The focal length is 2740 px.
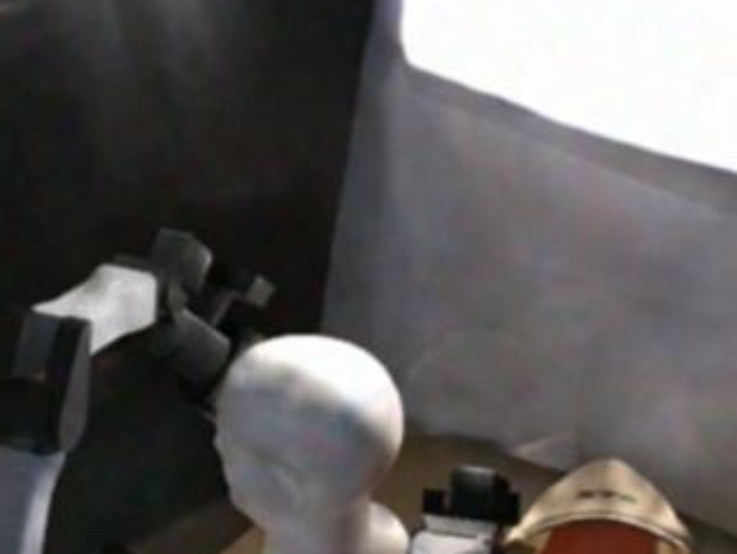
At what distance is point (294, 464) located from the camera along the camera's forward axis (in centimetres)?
272.1

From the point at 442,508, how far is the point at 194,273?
1.764 ft

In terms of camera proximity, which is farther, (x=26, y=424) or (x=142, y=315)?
(x=142, y=315)

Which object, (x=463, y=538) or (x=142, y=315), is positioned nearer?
(x=463, y=538)

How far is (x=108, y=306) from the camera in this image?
2684 millimetres

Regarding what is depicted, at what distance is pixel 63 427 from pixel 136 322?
0.668 feet

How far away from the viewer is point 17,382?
8.517 ft

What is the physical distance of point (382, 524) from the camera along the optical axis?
2.887 metres

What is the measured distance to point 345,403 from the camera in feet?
8.845

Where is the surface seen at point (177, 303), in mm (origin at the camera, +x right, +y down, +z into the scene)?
(-196, 27, 2818)

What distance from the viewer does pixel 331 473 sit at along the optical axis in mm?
2713

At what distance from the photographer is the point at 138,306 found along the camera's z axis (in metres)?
2.748

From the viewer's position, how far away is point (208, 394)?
2.887m

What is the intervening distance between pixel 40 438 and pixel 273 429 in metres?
0.255

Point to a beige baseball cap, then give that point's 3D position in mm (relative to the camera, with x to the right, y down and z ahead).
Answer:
(591, 494), at (233, 227, 2877)

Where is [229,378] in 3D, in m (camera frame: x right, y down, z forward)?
(-0.141, 0.102, 2.763)

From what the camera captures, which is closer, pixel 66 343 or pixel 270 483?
pixel 66 343

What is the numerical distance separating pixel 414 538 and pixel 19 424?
0.437m
